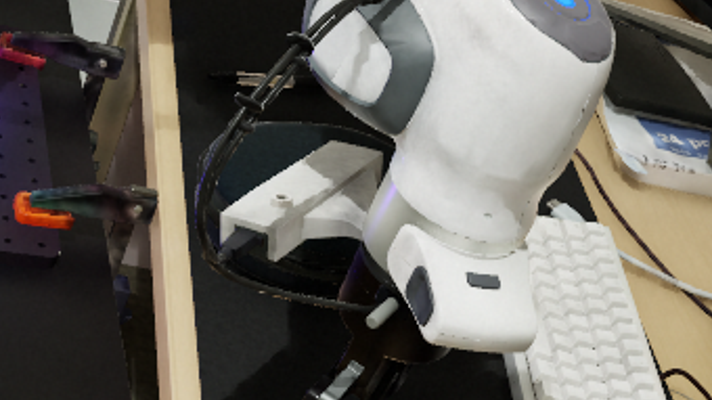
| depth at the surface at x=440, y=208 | 32 in |
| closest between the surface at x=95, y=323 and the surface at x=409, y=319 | the surface at x=409, y=319 |
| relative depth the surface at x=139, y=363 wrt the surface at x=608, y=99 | 24 in |
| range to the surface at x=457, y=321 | 31 in |
